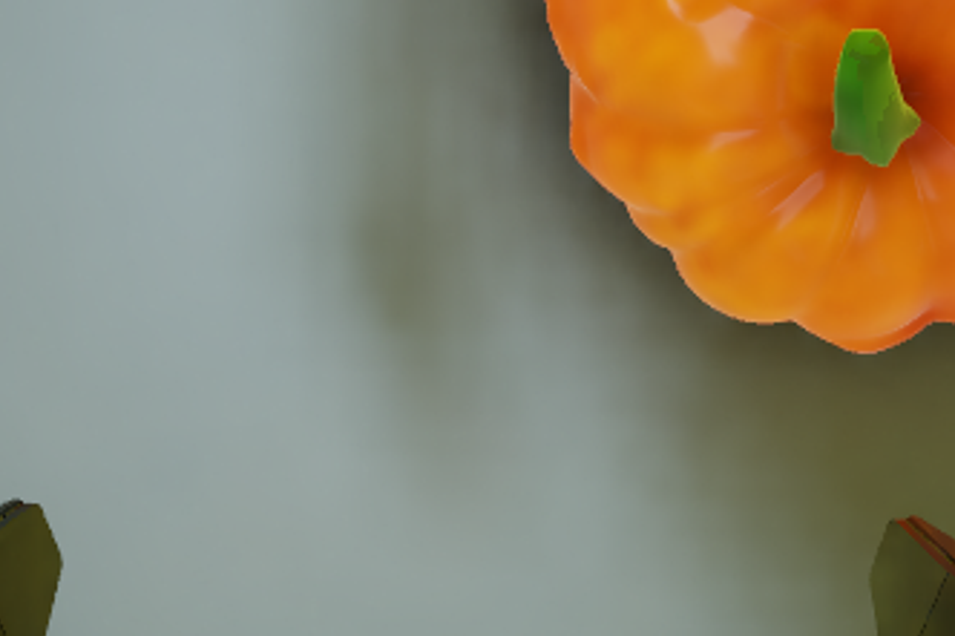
Relative to the jaws, the side-to-side position of the orange pumpkin is 44 millimetres right.
The lateral offset of the surface at 582,139 from the gripper fingertips is 14 millimetres right.
Measured from the fingertips, the surface at 504,294 is 91 millimetres away.
Looking through the camera, the orange pumpkin is about 177 millimetres away.
